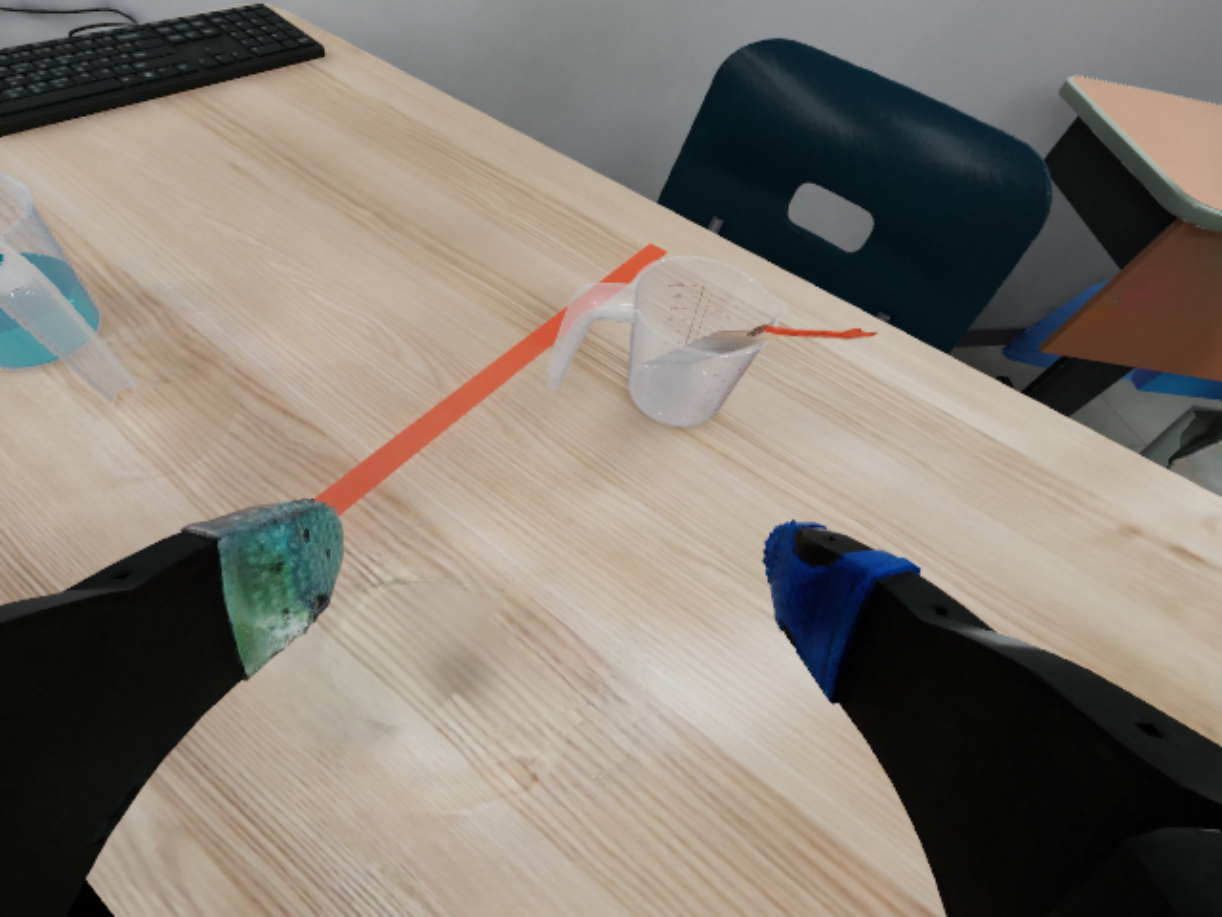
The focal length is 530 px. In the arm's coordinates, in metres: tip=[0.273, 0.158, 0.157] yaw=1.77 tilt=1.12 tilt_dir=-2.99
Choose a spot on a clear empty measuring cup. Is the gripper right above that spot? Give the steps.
Clear empty measuring cup: pixel (680, 386)
Spot straight below the gripper: (539, 685)
Offset right in the picture ≈ 0.070 m
Offset up in the picture ≈ 0.174 m
Picture right, in the arm's axes = (cos(yaw), sin(yaw)) = (cos(1.77), sin(1.77)) = (-0.198, 0.980)
Picture up, in the arm's axes = (-sin(yaw), cos(yaw)) = (-0.980, -0.198)
Move = offset right × picture right + offset up × picture up = 0.070 × (-0.198, 0.980) + 0.174 × (-0.980, -0.198) = (-0.184, 0.034) m
Goal = tip + move = (0.273, 0.158) + (-0.184, 0.034) = (0.089, 0.192) m
Length of the move = √((-0.184)² + 0.034²) = 0.187 m
Lined up (within 0.02 m)? 0.187 ≥ 0.02, so no
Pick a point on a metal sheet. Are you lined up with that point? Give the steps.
Metal sheet: pixel (734, 341)
Spot straight below the gripper: (539, 685)
Offset right in the picture ≈ 0.088 m
Offset up in the picture ≈ 0.169 m
Picture right, in the arm's axes = (cos(yaw), sin(yaw)) = (cos(1.77), sin(1.77)) = (-0.198, 0.980)
Picture up, in the arm's axes = (-sin(yaw), cos(yaw)) = (-0.980, -0.198)
Move = offset right × picture right + offset up × picture up = 0.088 × (-0.198, 0.980) + 0.169 × (-0.980, -0.198) = (-0.183, 0.053) m
Goal = tip + move = (0.273, 0.158) + (-0.183, 0.053) = (0.090, 0.211) m
Length of the move = √((-0.183)² + 0.053²) = 0.191 m
Lined up (within 0.02 m)? 0.191 ≥ 0.02, so no
